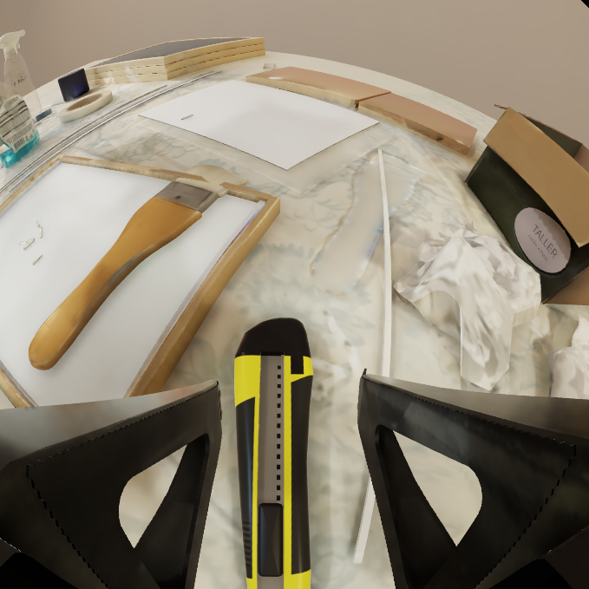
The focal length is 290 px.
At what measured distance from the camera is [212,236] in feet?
0.614

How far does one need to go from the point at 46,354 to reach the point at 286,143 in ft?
0.925

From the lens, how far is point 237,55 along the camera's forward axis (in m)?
0.552

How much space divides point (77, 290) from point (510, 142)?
360 mm

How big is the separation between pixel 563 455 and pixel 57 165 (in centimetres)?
42.7

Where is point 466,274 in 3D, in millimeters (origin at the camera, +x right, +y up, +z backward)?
(91, 11, -138)

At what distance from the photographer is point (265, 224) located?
19.7 cm

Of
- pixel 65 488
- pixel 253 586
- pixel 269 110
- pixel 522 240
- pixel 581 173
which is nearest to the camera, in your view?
pixel 65 488

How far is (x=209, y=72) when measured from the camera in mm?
488

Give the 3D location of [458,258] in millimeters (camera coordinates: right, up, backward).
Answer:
(85, 19, -137)

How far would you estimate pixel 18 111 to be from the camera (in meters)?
0.259

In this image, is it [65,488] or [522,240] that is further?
[522,240]

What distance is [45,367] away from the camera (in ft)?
0.399

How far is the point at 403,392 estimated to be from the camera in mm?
53

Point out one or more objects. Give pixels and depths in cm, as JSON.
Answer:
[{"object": "spray bottle", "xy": [16, 140], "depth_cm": 27.8}, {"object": "wooden framed white board", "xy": [180, 341], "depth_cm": 14.2}, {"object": "flat brush", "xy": [178, 202], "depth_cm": 19.6}, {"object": "crumpled white tissue", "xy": [458, 268], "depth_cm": 13.7}, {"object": "white rectangular sheet", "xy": [293, 134], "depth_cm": 29.6}]

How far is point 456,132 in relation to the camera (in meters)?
0.338

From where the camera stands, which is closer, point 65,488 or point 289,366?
point 65,488

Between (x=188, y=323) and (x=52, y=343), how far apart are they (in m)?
0.088
